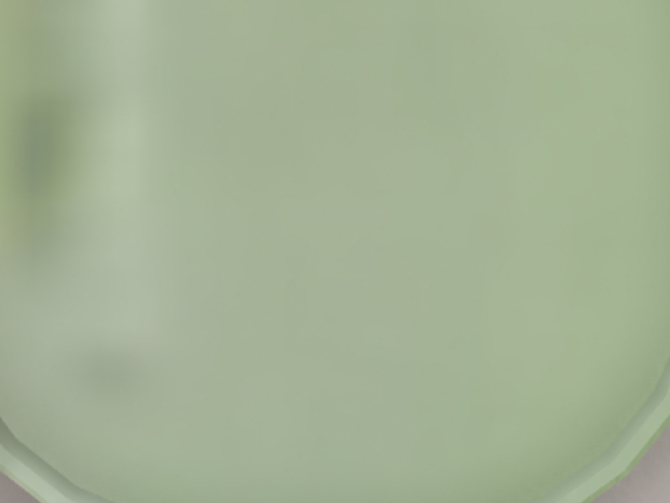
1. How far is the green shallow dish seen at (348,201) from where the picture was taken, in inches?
Approx. 5.9 in
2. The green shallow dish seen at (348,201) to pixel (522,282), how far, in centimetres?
Approx. 1.6 cm
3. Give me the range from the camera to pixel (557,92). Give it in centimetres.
Approx. 14.8 cm
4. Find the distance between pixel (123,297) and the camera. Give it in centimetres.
Approx. 15.0 cm
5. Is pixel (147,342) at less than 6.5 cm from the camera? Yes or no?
No
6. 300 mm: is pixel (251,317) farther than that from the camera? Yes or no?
No
